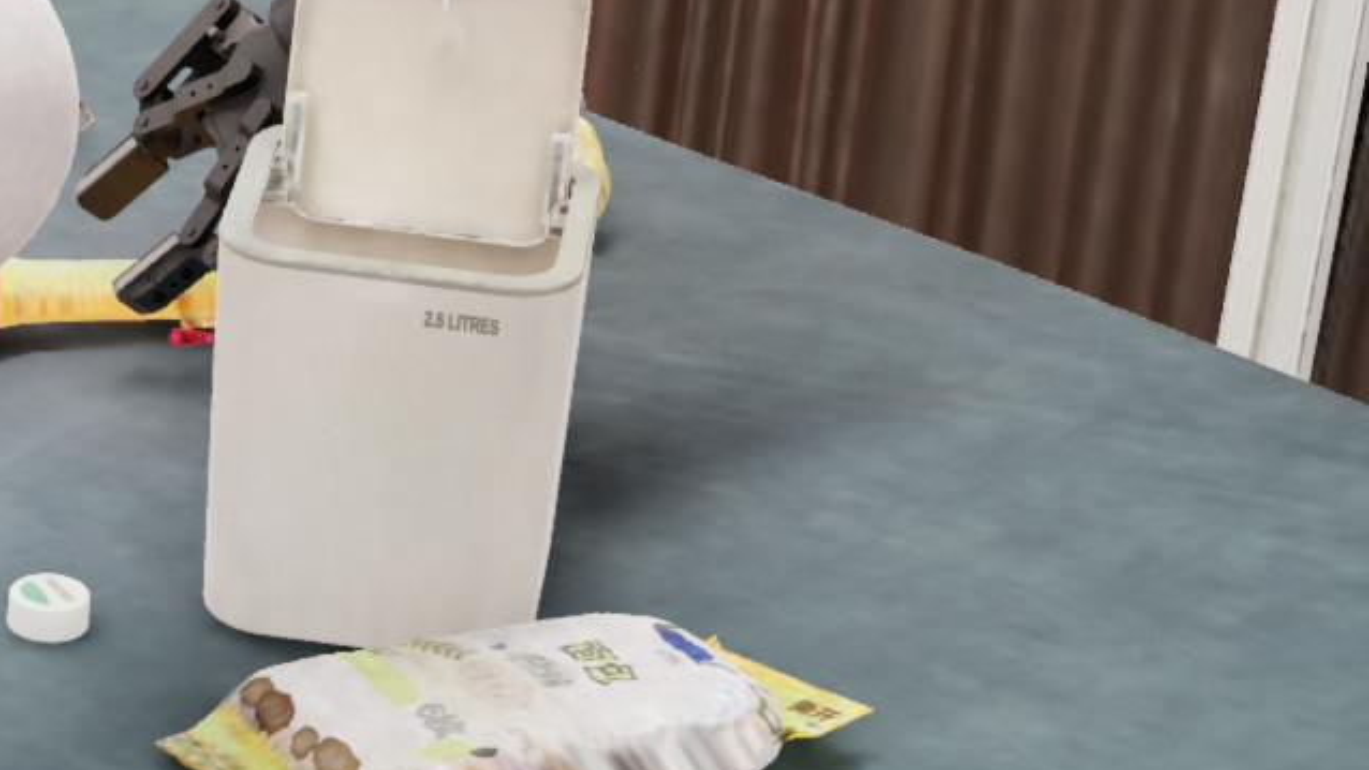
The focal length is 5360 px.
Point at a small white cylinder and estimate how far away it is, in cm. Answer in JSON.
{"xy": [37, 605], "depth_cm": 202.6}
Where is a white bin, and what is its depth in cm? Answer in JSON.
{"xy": [378, 432], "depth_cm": 200.8}
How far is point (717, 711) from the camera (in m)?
1.962
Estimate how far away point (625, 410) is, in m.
2.271
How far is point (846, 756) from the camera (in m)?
2.012
